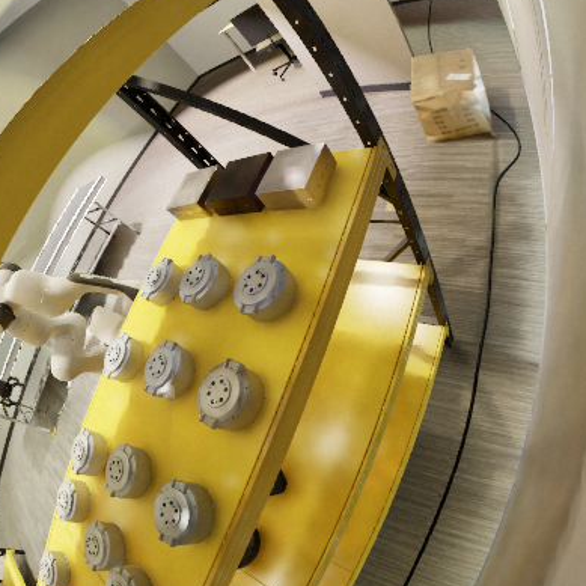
Question: Give me the width of the grey metal cylinder seen at (262,283), please.
(1) 91 mm
(2) 42 mm
Answer: (1) 91 mm

Question: Straight-line distance, the grey metal cylinder seen at (262,283) to the grey box seen at (293,183)?
(1) 190 mm
(2) 296 mm
(3) 122 mm
Answer: (1) 190 mm

Question: Pick the nearer of the grey box seen at (293,183) and the big carton seen at (464,103).
(1) the big carton
(2) the grey box
Answer: (2) the grey box

